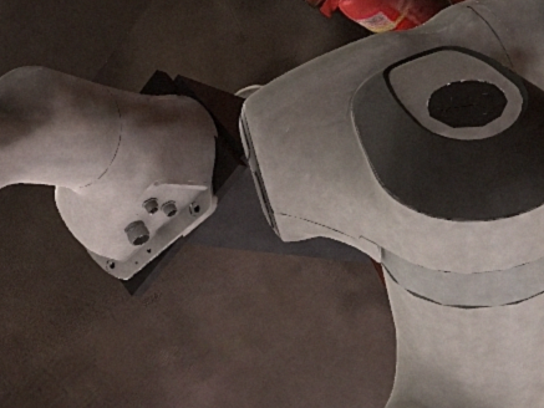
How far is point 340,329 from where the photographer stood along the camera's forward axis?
1841 mm

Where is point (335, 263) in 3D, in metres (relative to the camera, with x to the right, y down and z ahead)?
(0.131, 0.121, 1.861)

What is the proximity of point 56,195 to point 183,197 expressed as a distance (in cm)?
14.7

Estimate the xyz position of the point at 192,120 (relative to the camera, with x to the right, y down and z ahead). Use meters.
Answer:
(-0.086, -0.093, 1.015)

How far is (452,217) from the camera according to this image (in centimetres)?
34.1

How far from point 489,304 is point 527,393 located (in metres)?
0.057

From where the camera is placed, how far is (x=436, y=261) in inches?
14.05

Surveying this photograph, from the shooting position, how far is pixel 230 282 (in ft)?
6.546

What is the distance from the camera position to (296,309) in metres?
1.900

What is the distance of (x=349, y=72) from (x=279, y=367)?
5.045 feet

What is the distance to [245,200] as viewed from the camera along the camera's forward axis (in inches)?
43.25

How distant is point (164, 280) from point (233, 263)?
18.8cm

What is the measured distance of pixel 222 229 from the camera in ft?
3.652

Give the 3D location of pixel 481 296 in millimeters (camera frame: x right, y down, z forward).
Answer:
(84, 37, 361)

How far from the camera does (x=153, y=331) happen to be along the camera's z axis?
2095 millimetres

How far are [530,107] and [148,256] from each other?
0.750 meters

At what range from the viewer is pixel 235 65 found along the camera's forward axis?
6.710 ft

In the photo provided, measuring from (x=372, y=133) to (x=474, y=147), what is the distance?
0.051 metres
